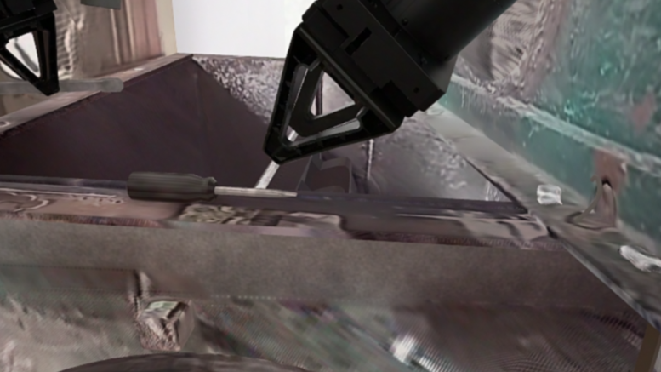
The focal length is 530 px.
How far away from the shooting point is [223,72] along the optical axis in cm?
97.9

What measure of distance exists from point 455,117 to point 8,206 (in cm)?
44.5

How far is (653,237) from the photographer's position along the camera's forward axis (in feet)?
0.97

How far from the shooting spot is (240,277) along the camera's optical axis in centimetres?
40.3

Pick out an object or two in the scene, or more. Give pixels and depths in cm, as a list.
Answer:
- screwdriver (187, 192): 36.7 cm

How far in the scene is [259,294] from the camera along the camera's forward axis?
0.41 meters

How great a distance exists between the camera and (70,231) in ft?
1.34

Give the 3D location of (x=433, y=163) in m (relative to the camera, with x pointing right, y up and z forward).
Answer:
(0.197, 0.042, 0.997)

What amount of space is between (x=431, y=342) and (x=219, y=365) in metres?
0.16

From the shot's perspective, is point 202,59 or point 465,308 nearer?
point 465,308

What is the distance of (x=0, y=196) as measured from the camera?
0.39m

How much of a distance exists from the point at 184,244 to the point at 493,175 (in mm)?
254

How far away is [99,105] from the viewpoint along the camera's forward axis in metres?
0.68

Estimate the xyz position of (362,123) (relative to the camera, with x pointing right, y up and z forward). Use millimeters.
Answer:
(15, 29, 245)

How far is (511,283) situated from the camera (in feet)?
1.22

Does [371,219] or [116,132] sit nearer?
[371,219]

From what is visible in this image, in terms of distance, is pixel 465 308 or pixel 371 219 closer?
pixel 371 219

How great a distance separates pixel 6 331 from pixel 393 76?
41.2 cm
